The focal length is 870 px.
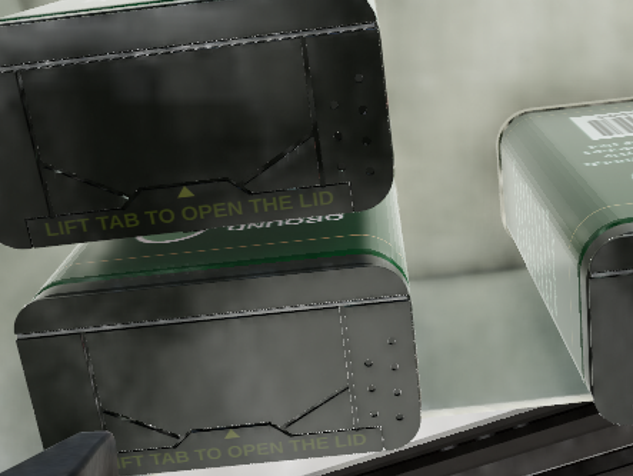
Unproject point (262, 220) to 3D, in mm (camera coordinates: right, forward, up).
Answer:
(-7, 121, 2)

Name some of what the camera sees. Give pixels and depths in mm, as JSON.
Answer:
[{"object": "spice tin", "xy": [297, 50], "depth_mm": 113}]

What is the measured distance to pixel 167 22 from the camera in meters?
0.112

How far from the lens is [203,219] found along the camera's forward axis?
12.2 centimetres

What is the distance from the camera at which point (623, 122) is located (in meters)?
0.176

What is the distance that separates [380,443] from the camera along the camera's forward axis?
0.437 ft

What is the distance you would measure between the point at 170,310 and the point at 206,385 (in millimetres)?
13

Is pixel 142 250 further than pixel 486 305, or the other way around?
pixel 486 305

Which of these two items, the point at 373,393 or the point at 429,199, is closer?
the point at 373,393

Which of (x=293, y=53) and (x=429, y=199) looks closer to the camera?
(x=293, y=53)

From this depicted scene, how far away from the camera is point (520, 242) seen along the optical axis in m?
0.182

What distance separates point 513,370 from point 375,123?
0.244ft

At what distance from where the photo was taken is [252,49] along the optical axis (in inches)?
4.45

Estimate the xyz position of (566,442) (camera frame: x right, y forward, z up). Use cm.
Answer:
(6.0, 21.0, -4.9)

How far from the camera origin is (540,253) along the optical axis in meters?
0.159

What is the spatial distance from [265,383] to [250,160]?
1.34 inches

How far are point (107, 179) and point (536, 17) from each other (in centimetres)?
11.0

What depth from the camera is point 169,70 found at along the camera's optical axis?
4.51 inches
